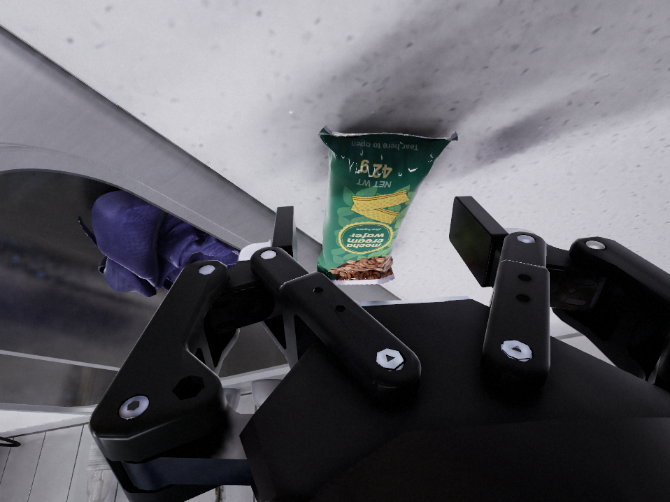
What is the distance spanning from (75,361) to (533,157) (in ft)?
1.788

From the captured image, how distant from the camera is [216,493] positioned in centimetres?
59.4

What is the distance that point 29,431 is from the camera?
1.101m

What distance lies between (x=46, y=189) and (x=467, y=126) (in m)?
0.394

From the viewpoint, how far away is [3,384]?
697 millimetres

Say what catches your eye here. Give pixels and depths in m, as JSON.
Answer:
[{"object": "clear soap pump bottle", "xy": [97, 478], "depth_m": 0.796}, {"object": "green snack bar", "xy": [357, 213], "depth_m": 0.177}]

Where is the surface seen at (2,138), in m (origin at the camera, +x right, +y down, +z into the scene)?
(-0.131, -0.044, 0.144)

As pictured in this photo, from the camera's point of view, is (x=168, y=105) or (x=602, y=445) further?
(x=168, y=105)

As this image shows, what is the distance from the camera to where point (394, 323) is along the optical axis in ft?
0.311

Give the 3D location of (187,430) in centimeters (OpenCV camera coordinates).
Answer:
(-2.8, 3.4, 7.2)

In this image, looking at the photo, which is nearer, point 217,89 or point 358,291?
point 217,89

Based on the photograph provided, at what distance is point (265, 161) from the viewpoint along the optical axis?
0.176 meters

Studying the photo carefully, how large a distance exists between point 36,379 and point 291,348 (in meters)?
0.894

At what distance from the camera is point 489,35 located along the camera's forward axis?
0.432 feet

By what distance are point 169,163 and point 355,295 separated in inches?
7.54

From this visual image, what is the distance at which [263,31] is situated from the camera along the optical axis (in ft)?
0.403

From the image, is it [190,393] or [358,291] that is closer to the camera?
[190,393]

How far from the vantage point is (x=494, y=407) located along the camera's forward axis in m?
0.073
